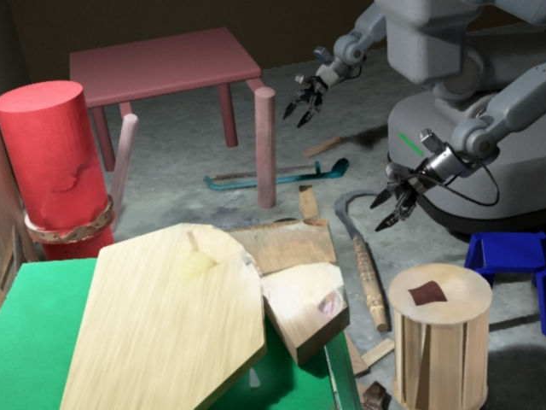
| measured depth of the pale wooden slatted cylinder at 432,379 | 4.6ft |
| the large red cylinder at 49,169 to the low blue stool at 519,253 straight line | 3.5ft |
| Euclidean the spot at pixel 380,48–the teal hacksaw at 343,165 | 4.4ft |
| the teal hacksaw at 343,165 depth value | 7.9ft |
| nearest pick (the low blue stool at 519,253, the sickle at 362,261) | The low blue stool |
| depth to the spot at pixel 299,335 | 2.8ft |
| the wooden block at 305,284 distance from viewpoint | 3.1ft |
| the pale board at 144,335 z distance from camera | 2.9ft |
